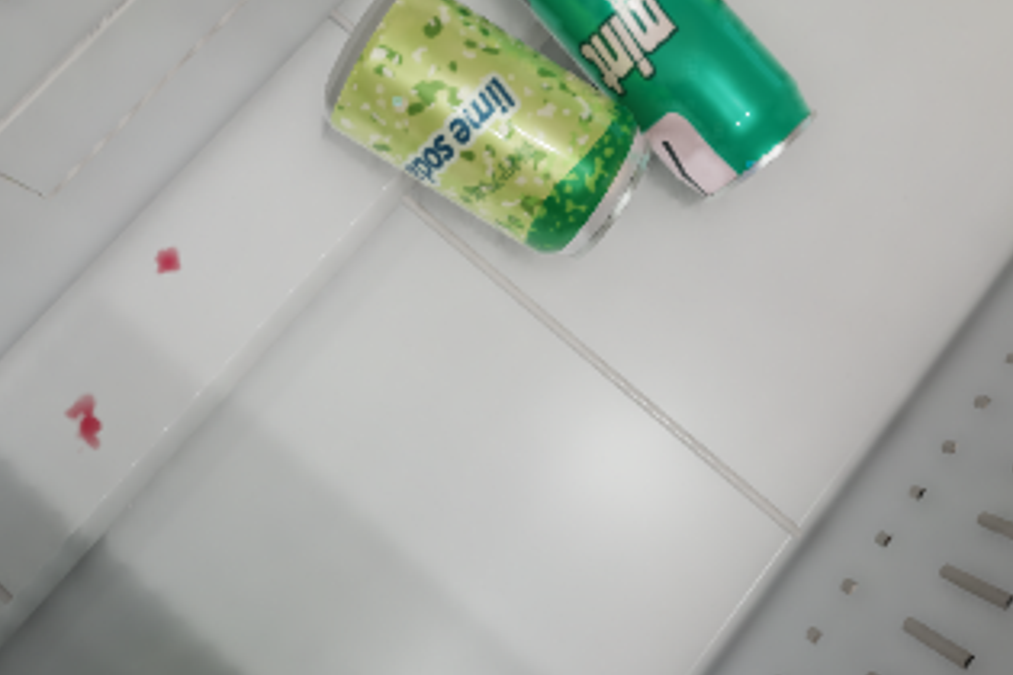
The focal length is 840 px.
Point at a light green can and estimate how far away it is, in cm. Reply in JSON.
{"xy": [458, 133], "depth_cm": 29.4}
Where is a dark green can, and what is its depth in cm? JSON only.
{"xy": [664, 30], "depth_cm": 31.2}
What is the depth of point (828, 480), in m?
0.34
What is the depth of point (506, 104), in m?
0.29
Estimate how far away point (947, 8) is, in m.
0.38
